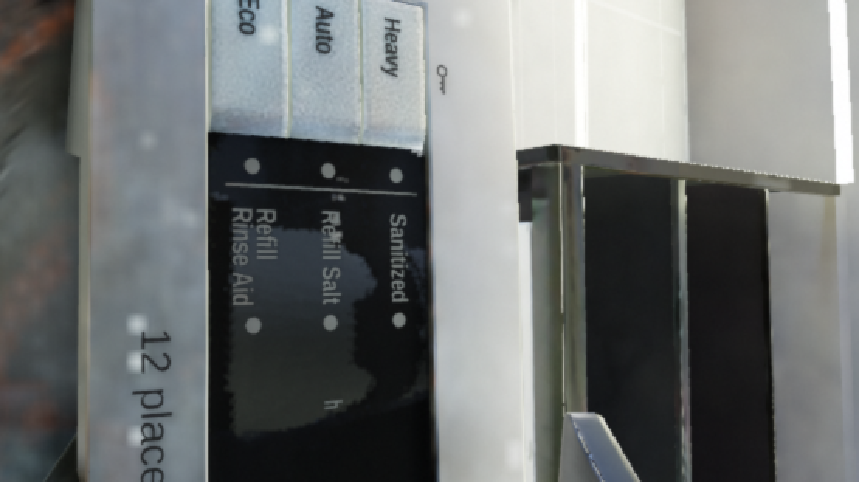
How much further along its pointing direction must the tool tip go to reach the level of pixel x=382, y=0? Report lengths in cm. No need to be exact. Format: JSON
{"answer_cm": 1}
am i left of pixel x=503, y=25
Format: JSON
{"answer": true}
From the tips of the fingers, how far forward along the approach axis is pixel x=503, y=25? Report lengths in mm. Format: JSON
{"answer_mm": 27}
